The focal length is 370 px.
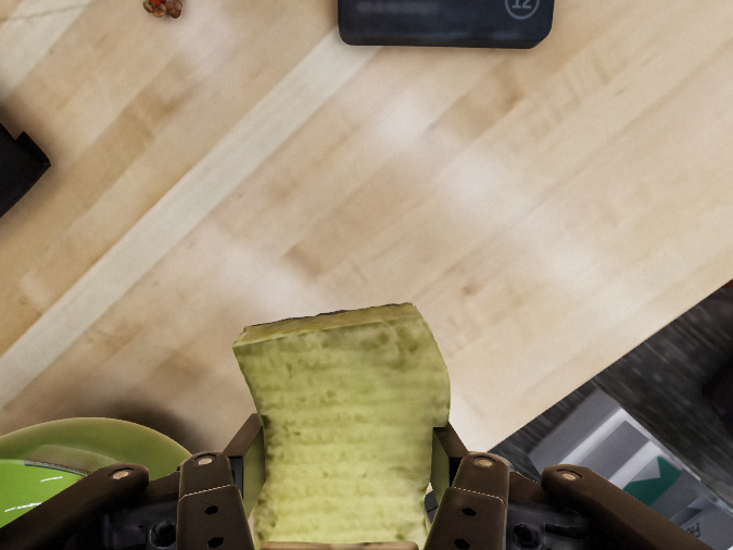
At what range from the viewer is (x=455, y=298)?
257 mm

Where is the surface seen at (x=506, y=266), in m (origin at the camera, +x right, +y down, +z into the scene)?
(0.093, -0.005, 0.254)

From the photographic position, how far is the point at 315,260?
250 millimetres

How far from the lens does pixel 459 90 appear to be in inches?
9.19

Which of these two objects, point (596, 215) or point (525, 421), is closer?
point (596, 215)

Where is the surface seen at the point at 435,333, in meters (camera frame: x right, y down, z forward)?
(0.048, 0.041, 0.261)

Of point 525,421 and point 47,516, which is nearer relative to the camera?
point 47,516

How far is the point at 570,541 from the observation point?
0.086 m

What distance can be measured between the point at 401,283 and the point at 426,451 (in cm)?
13.8

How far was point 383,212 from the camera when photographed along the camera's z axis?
0.245 m

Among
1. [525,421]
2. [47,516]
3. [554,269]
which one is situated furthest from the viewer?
[525,421]

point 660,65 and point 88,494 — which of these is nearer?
point 88,494

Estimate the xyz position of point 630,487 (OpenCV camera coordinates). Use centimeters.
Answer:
(78.2, 63.2, 112.2)

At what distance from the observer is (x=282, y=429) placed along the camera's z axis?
0.127 m

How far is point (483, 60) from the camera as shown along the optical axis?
23.1cm

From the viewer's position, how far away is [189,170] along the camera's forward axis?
9.34 inches

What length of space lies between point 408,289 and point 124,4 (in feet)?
0.803

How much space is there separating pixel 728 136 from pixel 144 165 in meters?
0.366

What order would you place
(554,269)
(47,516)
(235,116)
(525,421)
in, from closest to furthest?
(47,516)
(235,116)
(554,269)
(525,421)

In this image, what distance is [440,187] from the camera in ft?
0.799

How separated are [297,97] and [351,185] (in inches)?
2.45

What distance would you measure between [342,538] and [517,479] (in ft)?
0.244

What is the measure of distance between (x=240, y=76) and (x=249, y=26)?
0.028 metres
